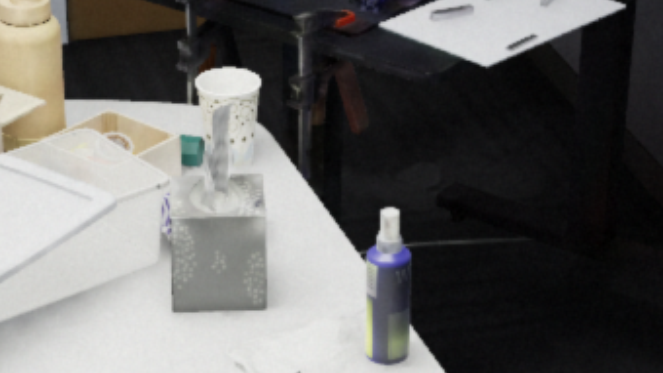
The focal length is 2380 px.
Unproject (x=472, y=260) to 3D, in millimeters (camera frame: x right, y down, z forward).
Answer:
(263, 138, 4419)

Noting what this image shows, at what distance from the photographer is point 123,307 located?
2.864 metres

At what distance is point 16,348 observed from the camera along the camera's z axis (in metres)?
2.778

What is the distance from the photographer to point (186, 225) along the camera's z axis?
2.797 metres

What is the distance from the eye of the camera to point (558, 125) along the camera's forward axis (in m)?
4.940

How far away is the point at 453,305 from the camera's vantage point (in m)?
4.269

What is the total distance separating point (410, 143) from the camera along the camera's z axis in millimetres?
4864

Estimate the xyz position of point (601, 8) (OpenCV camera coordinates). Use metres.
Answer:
(0.376, -0.247, 3.311)

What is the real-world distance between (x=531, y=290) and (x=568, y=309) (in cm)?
9.4

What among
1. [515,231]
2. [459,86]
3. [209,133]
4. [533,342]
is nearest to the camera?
[209,133]

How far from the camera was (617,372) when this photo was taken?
406.7 cm

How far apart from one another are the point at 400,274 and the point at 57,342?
0.421 m

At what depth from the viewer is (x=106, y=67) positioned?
5.201 meters

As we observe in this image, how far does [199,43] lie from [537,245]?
4.272 feet

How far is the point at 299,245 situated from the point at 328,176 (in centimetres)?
47.8

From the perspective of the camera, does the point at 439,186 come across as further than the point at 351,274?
Yes

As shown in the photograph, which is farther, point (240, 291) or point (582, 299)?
point (582, 299)
